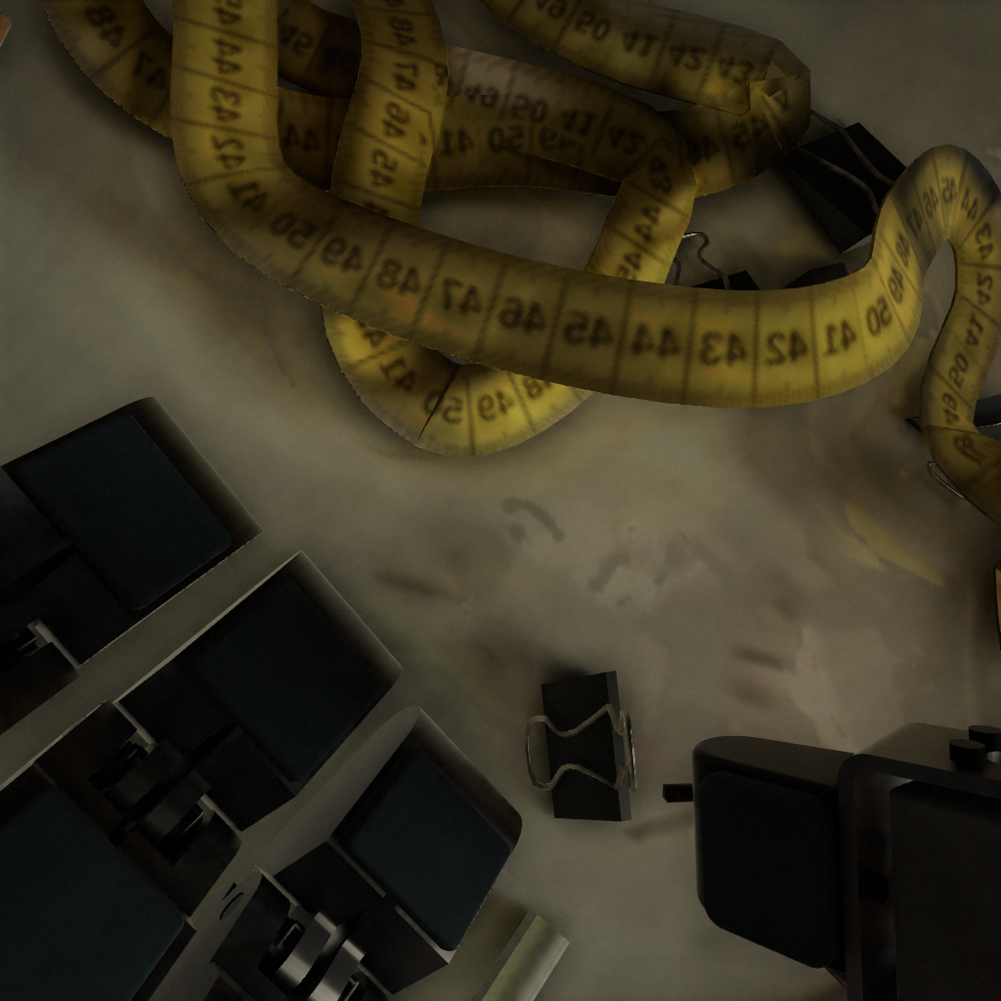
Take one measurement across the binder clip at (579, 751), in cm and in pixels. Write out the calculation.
Real size ≈ 2.6 cm
Edges: (572, 678), (587, 820)
Size in the image = √((587 − 572)² + (820 − 678)²) = 143 px
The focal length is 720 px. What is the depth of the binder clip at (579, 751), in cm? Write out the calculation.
Distance = focal length × real size / size in the image = 720 × 2.6 / 143 = 13.1 cm
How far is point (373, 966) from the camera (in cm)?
9.9
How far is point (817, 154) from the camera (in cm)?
16.3
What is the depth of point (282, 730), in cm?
9.5
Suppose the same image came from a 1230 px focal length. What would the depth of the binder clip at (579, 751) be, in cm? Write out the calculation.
Distance = focal length × real size / size in the image = 1230 × 2.6 / 143 = 22.4 cm
